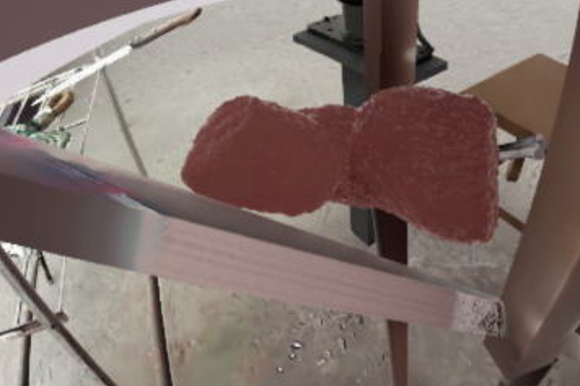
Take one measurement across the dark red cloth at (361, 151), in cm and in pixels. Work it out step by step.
Real span: about 11.3 cm
Opposite edges: (202, 126), (498, 173)
Span in pixels = sqrt((498 - 202)^2 + (173 - 126)^2) = 300 px
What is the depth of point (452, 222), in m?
0.158
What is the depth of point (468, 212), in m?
0.159
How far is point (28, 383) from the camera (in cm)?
58.2
